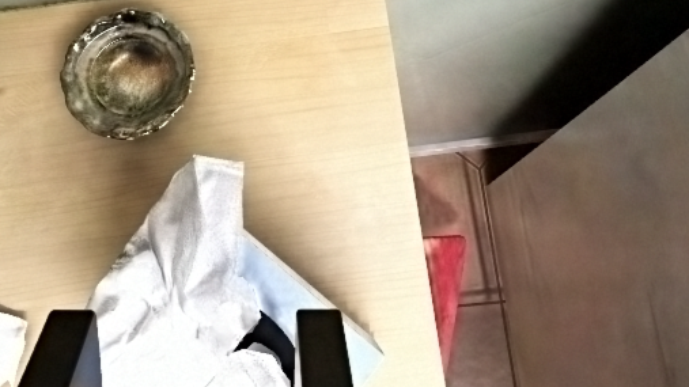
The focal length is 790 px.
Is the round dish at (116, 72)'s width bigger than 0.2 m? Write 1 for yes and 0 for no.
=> 0
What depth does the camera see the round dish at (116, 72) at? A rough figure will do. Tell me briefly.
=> Somewhere near 0.56 m.
